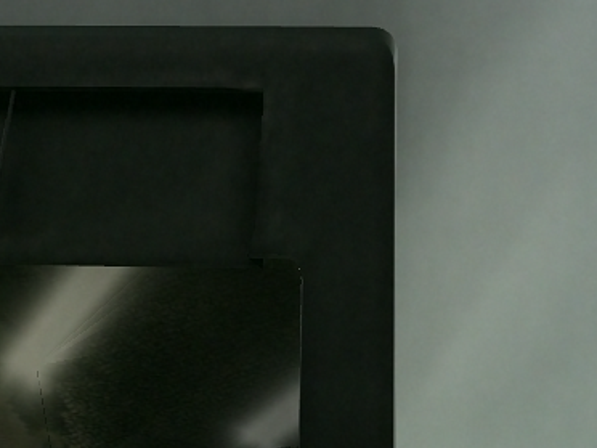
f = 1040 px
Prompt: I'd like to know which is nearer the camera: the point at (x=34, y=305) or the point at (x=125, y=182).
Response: The point at (x=125, y=182) is the nearer one.

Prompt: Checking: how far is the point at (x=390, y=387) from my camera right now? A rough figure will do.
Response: 11 centimetres or so.

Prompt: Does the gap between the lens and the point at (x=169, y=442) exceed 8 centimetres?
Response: yep

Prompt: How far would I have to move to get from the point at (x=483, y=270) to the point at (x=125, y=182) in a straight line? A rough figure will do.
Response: Just about 15 centimetres.

